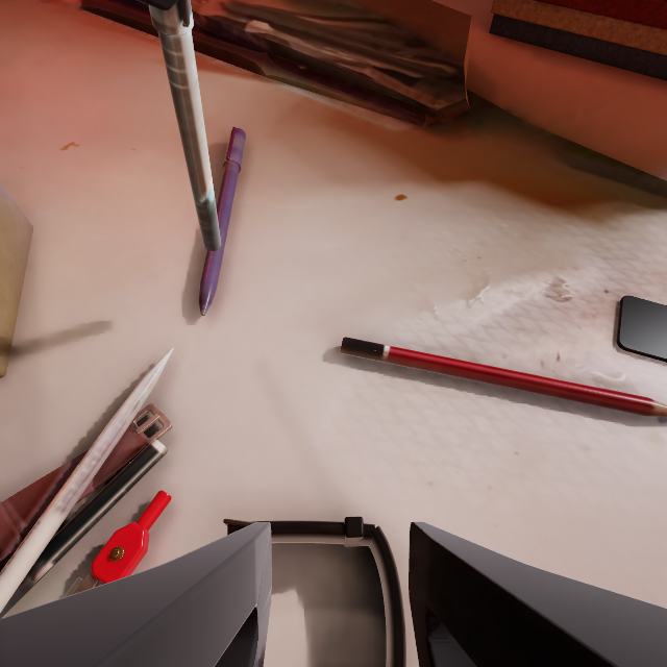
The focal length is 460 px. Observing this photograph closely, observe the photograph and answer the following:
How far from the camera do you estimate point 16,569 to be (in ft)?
0.539

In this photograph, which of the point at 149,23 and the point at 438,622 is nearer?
the point at 438,622

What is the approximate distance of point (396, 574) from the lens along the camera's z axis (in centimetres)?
16.0

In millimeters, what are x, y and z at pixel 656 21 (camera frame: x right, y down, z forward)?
(257, -249, 363)

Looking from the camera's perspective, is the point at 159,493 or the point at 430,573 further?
the point at 159,493

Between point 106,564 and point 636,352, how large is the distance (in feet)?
0.859

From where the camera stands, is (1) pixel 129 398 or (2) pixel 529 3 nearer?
(1) pixel 129 398

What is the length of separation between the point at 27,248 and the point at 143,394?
13.8 cm

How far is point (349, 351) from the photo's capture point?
0.229 m

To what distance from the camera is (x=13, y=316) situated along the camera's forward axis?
24.2 cm

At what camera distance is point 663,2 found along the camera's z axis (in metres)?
0.354

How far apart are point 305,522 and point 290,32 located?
0.377 metres

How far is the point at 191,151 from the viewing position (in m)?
0.163

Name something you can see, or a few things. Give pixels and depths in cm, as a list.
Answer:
- red pencil (623,403): 21.2 cm
- purple pen (211,265): 25.5 cm
- book (505,7): 40.8 cm
- black wristwatch (353,525): 16.8 cm
- white pointed stick (42,528): 17.2 cm
- red topped drawing compass (114,564): 17.3 cm

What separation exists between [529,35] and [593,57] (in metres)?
0.059

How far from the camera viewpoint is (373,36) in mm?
363

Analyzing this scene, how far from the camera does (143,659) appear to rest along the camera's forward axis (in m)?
0.031

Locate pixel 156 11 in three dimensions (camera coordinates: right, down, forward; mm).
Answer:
(-47, -85, 120)
